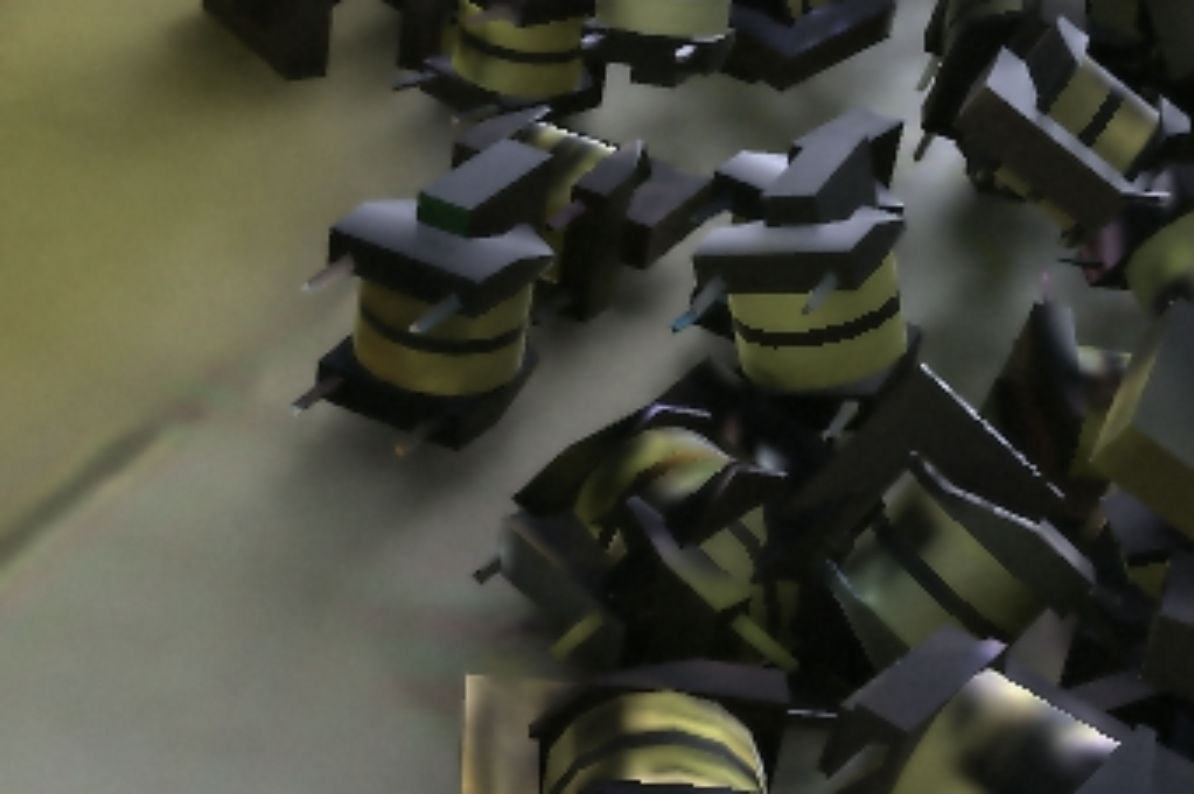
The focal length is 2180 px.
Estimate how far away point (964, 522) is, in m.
0.112
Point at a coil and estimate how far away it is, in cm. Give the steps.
Location: (460, 243)
Edge pixels: (399, 458), (444, 175)
Apparent size = √((444 - 399)² + (458 - 175)²) = 287 px
Actual size ≈ 1.7 cm
Depth = focal length · actual size / apparent size = 2180 · 1.7 / 287 = 12.9 cm
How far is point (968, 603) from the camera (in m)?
0.112
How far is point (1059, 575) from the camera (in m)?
0.111
